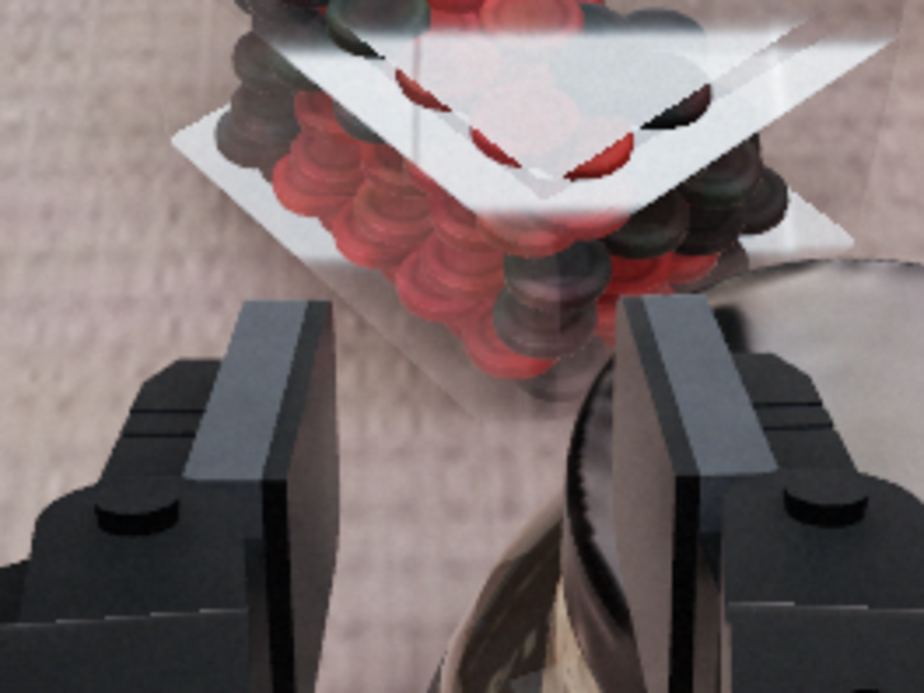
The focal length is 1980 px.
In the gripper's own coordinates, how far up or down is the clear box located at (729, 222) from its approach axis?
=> 3.3 cm down
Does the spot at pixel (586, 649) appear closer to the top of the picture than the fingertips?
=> no
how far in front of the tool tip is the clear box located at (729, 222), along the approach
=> ~16.2 cm
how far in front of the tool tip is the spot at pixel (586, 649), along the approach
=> ~4.3 cm
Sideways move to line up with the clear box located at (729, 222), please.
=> 4.3 cm right
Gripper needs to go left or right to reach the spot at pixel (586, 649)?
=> right
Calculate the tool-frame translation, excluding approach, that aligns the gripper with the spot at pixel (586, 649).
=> 1.2 cm right, 4.3 cm down
